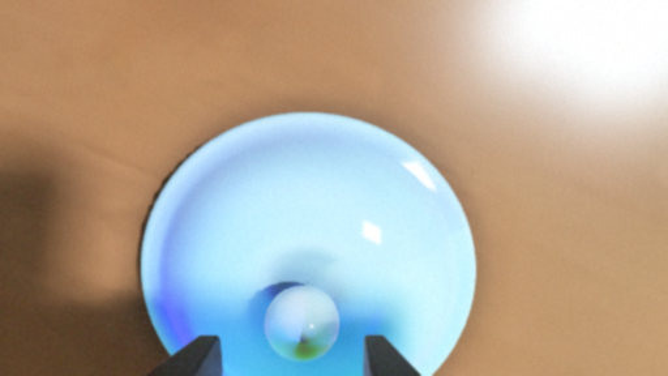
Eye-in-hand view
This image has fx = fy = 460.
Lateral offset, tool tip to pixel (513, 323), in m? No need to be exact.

About 0.07 m to the right.

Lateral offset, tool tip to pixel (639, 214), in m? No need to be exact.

About 0.11 m to the right.

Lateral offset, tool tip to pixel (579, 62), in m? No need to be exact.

About 0.08 m to the right.

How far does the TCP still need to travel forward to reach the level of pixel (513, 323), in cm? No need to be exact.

5 cm ahead.

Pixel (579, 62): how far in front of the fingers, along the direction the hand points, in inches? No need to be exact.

Estimated 2 in.

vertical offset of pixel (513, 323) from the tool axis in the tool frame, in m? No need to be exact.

Shift 0.02 m down.

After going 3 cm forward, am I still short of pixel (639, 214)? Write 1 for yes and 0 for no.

1

